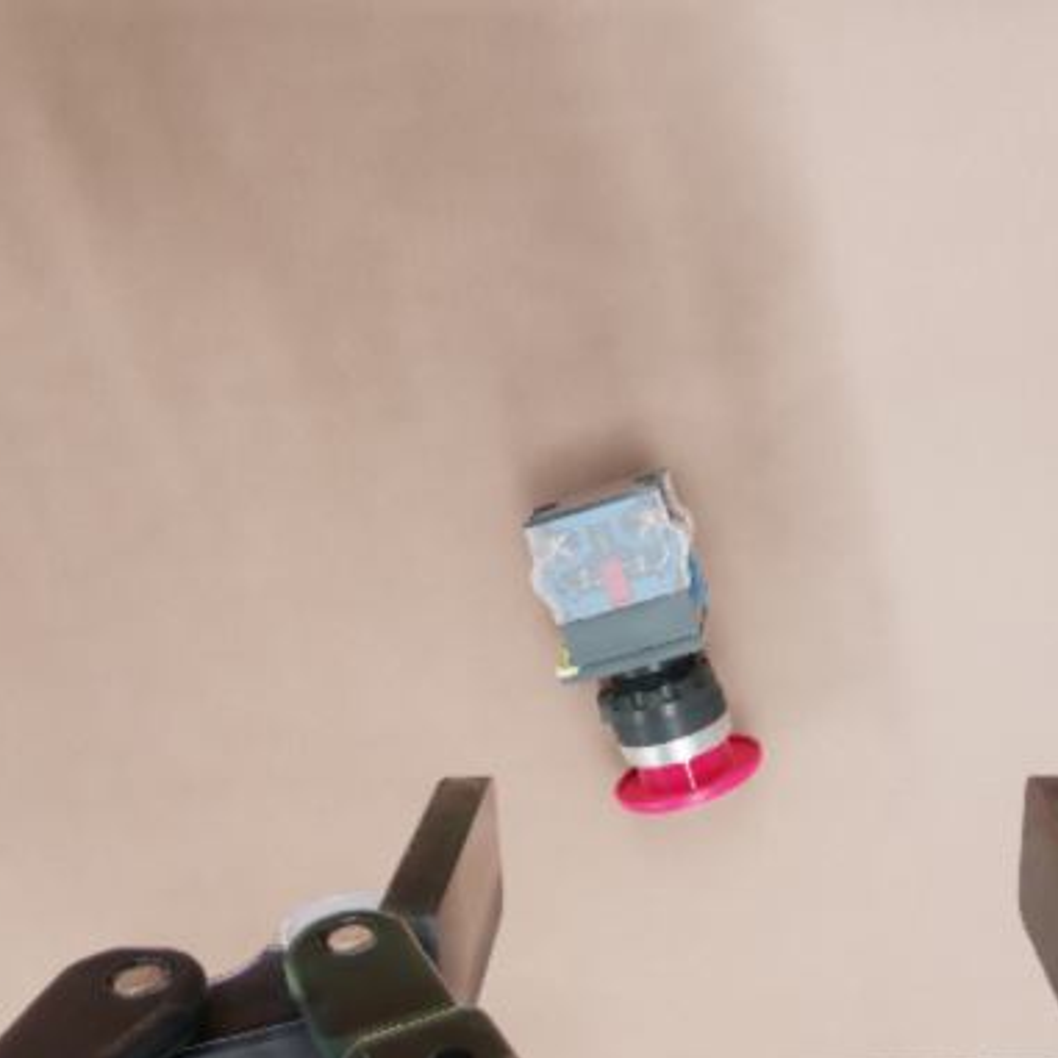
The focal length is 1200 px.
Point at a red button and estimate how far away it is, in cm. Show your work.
Pixel: (645, 590)
Opposite edges: (591, 489), (689, 808)
Apparent size = √((689 − 591)² + (808 − 489)²) = 334 px
Real size ≈ 7.8 cm
Distance from the camera = focal length × real size ÷ apparent size = 1200 × 7.8 ÷ 334 = 28.0 cm
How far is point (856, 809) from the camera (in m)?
0.330
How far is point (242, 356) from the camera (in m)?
0.287
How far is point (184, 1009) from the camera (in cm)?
10.8
